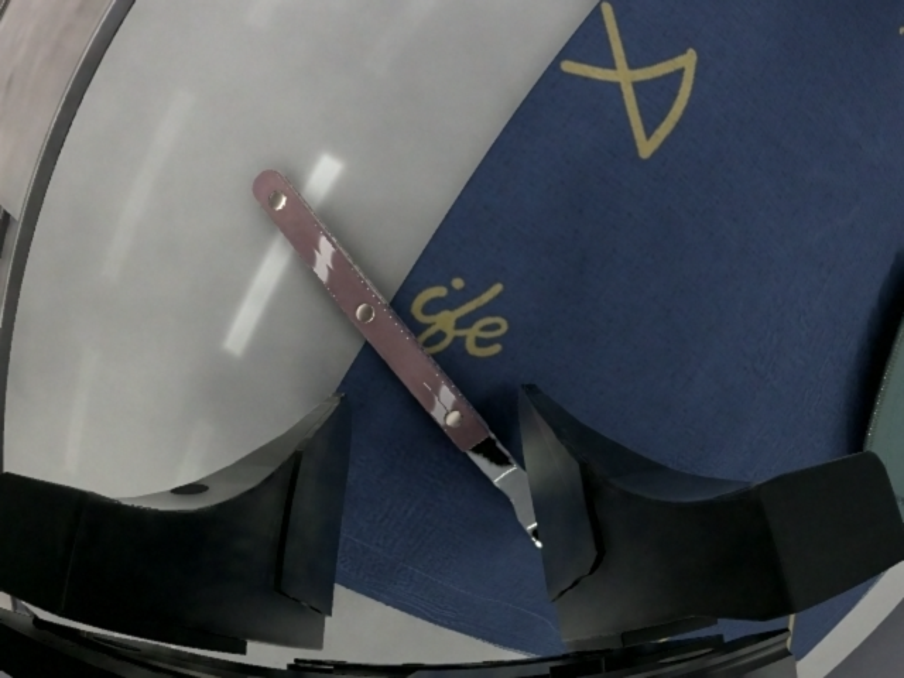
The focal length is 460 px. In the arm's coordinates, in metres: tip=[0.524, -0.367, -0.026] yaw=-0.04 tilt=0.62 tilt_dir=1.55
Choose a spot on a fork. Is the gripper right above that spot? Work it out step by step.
Fork: pixel (391, 336)
Spot straight below the gripper: (432, 374)
Offset right in the picture ≈ -0.013 m
Offset up in the picture ≈ 0.013 m
Picture right, in the arm's axes = (cos(yaw), sin(yaw)) = (cos(-0.04), sin(-0.04)) = (0.999, -0.040)
Picture up, in the arm's axes = (-sin(yaw), cos(yaw)) = (0.040, 0.999)
Move = offset right · picture right + offset up · picture up = -0.013 · (0.999, -0.040) + 0.013 · (0.040, 0.999) = (-0.012, 0.014) m
New position = tip + move = (0.524, -0.367) + (-0.012, 0.014) = (0.512, -0.353) m
Length of the move = √((-0.012)² + 0.014²) = 0.018 m
Lined up (within 0.02 m)? 0.018 < 0.02, so yes
